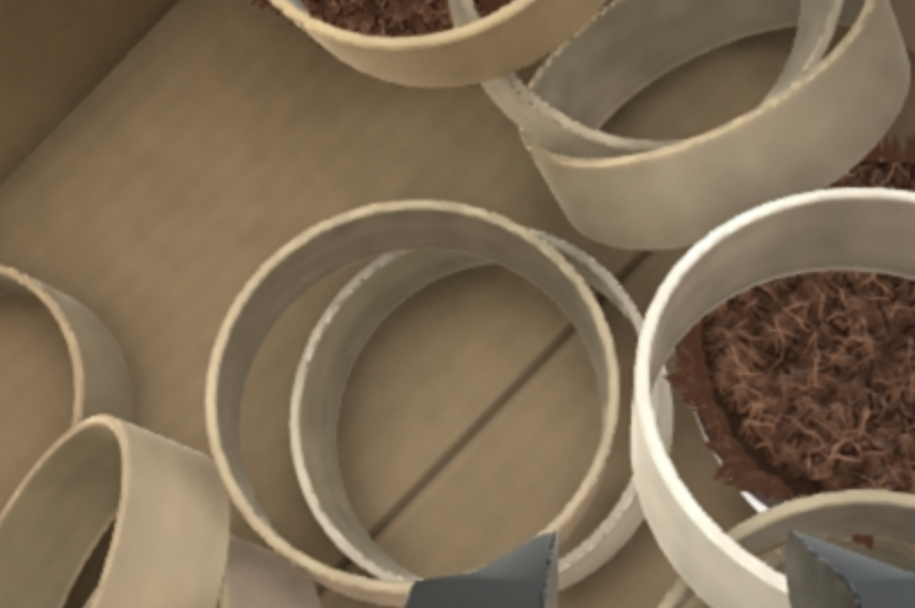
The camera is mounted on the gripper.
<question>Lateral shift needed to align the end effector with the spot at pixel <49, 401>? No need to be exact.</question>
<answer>Estimate: 16 cm left.</answer>
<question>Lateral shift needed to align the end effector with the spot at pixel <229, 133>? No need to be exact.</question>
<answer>Estimate: 12 cm left.</answer>
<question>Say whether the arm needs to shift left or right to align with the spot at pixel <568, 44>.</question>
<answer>Going by the photo, left.</answer>
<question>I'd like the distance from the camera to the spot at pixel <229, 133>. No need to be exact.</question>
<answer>Maybe 36 cm.</answer>
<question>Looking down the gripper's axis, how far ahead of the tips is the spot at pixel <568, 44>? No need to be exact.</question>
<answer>I'd say 18 cm.</answer>
